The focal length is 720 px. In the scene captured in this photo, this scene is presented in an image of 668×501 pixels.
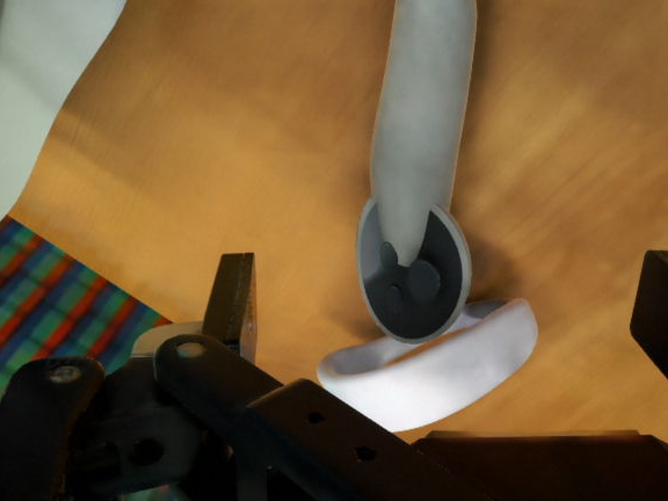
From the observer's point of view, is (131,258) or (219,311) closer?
(219,311)

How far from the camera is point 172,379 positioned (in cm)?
10.7

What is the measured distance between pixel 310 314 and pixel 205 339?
0.877 ft

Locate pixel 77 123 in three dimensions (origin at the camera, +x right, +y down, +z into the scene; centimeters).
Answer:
(-12.6, -6.2, 35.0)

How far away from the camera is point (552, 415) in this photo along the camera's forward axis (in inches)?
15.08

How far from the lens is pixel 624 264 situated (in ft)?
1.074

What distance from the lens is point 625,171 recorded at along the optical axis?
304mm

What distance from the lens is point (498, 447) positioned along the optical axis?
0.097 metres

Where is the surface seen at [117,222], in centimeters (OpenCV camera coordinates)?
(-11.4, -1.5, 37.7)

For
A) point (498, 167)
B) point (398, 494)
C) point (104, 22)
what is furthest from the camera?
point (498, 167)

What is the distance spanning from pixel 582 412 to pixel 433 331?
110 mm

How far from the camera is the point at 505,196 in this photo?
0.322 m

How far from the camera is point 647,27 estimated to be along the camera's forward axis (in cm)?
27.3

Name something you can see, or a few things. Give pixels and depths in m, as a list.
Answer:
- controller (447, 377): 0.274 m

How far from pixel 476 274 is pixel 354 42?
4.85 inches

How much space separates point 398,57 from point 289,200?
10.7 centimetres

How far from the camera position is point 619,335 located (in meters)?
0.348

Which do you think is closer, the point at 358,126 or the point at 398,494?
the point at 398,494
